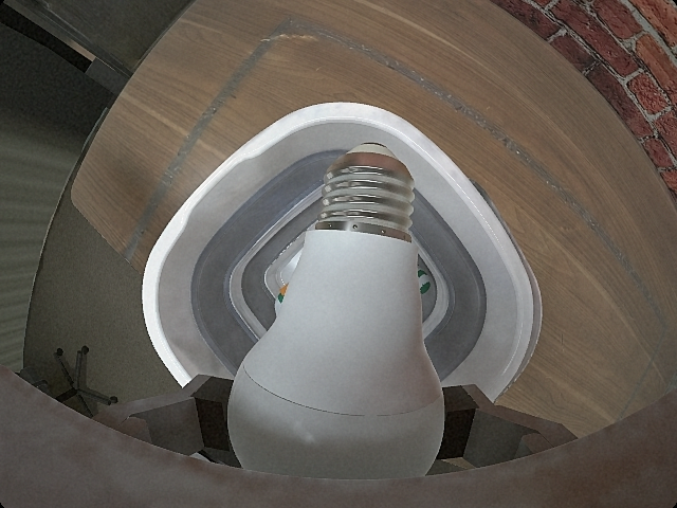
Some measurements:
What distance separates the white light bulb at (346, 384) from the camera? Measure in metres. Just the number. 0.051
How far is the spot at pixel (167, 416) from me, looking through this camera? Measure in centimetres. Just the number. 5.6
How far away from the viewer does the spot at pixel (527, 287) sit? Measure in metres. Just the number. 0.162
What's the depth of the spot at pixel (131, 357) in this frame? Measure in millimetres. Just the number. 1283
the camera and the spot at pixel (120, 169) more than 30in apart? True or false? False.
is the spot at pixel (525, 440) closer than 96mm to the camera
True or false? True.
